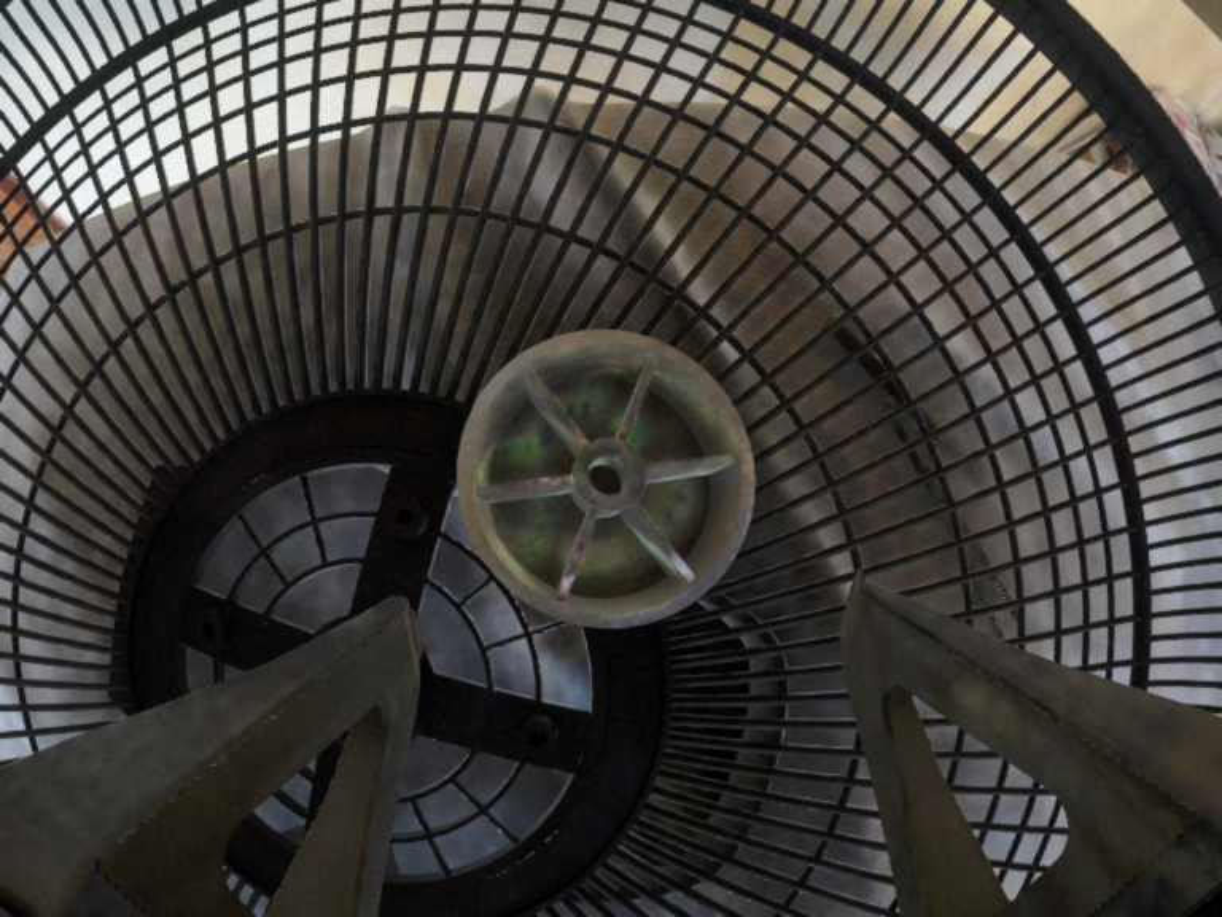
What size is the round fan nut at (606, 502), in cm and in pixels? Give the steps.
True size ≈ 5.3 cm
Edges: (606, 329), (606, 628)
Apparent size = 628 − 329 = 299 px
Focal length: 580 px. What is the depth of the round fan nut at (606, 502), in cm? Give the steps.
Depth = focal length × true size / apparent size = 580 × 5.3 / 299 = 10.3 cm
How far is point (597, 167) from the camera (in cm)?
15.3
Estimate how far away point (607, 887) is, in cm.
10.3
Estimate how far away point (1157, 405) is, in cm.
16.4
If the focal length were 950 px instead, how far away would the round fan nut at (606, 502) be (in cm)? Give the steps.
Depth = focal length × true size / apparent size = 950 × 5.3 / 299 = 16.8 cm
